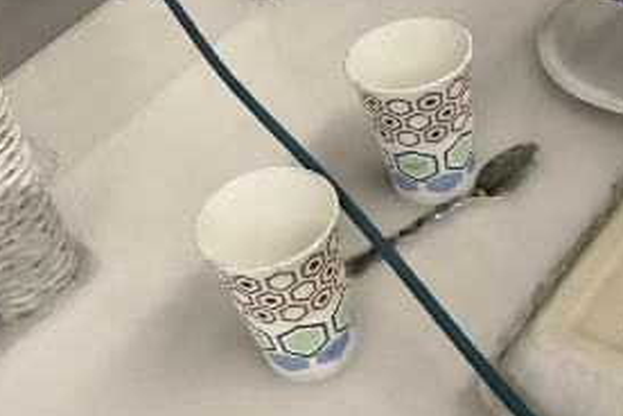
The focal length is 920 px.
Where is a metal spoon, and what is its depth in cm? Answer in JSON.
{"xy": [504, 168], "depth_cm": 67.1}
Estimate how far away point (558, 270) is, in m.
0.546
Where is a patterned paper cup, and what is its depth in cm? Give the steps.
Location: (265, 256)
Edges: (259, 169), (287, 377)
Size in the image = sqrt((287 - 259)^2 + (377 - 169)^2) = 210 px
Physical size: about 13.1 cm
Distance from the camera = focal length * physical size / size in the image = 920 * 13.1 / 210 = 57.4 cm
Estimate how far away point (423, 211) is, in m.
0.669
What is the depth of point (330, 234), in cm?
52.5
